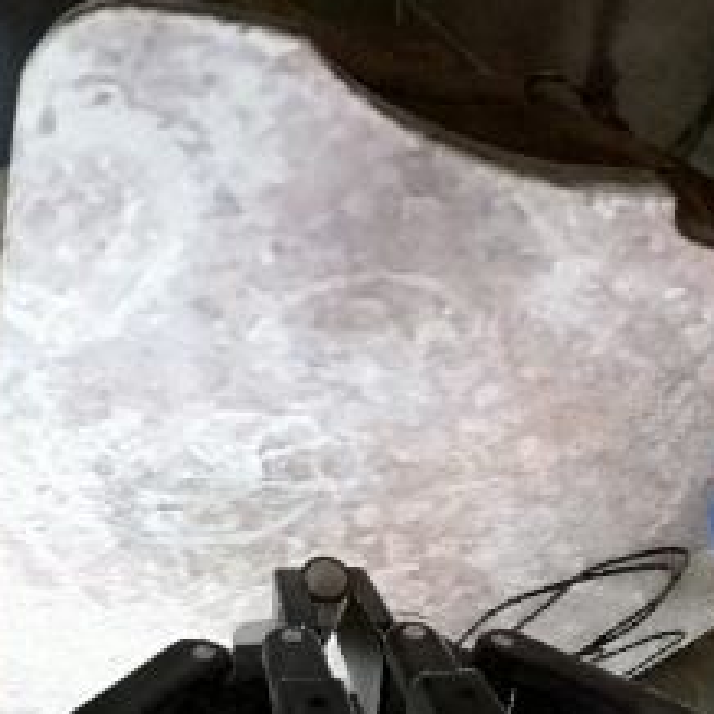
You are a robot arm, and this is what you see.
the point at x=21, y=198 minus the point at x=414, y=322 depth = -54 mm
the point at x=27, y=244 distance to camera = 153 mm
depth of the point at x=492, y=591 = 332 mm
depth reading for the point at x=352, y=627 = 146 mm
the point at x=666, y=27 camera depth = 677 mm
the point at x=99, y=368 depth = 186 mm
